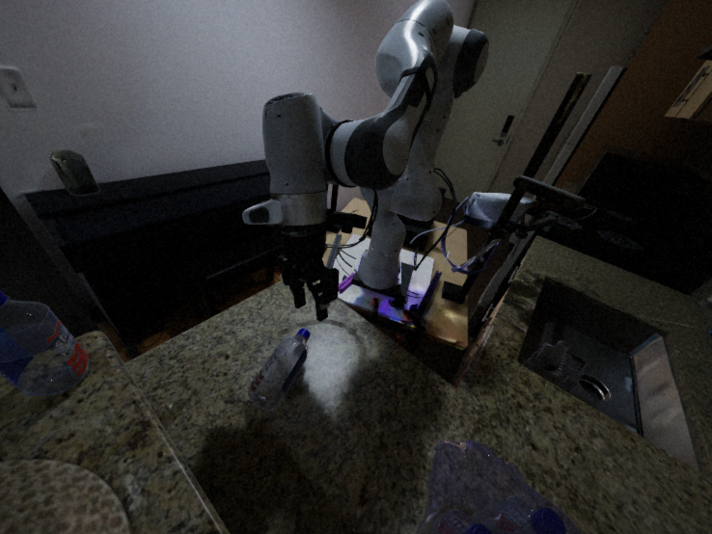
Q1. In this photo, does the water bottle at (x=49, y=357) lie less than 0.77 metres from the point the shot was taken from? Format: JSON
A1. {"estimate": true}

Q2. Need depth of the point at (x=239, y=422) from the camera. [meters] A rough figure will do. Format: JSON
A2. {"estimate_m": 0.48}

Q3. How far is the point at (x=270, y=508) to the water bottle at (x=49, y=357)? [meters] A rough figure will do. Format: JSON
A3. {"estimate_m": 0.37}

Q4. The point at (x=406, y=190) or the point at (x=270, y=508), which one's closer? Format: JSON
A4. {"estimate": "point at (x=270, y=508)"}

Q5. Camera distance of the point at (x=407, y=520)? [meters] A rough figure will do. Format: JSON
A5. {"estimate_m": 0.41}

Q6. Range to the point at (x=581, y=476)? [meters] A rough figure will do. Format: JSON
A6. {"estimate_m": 0.50}

